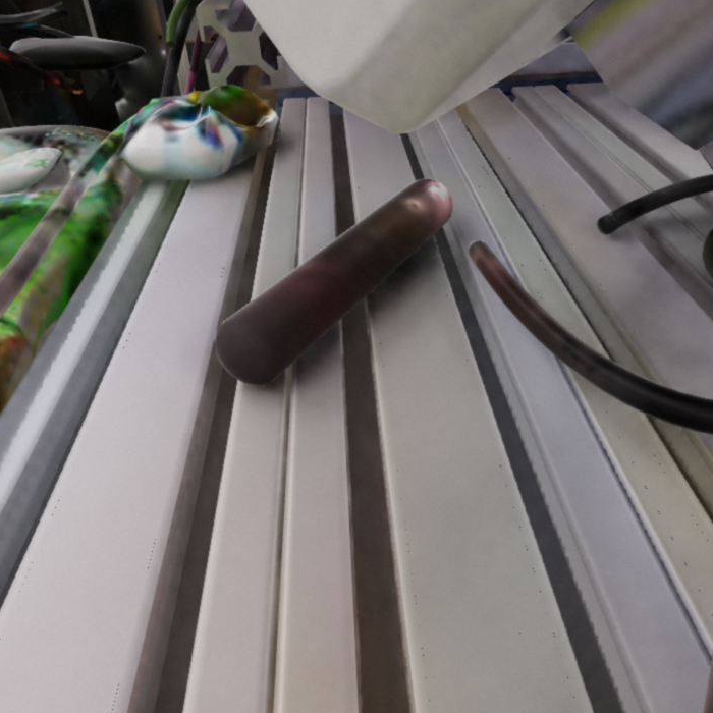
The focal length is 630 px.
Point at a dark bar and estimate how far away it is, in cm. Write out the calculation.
Pixel: (307, 290)
Opposite edges: (314, 254), (357, 303)
Apparent span = √((357 − 314)² + (303 − 254)²) = 65 px
Physical span ≈ 1.5 cm
Depth = focal length × physical span ÷ apparent span = 630 × 1.5 ÷ 65 = 14.5 cm
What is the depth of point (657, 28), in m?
0.094
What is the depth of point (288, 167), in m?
0.241
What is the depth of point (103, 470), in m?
0.116
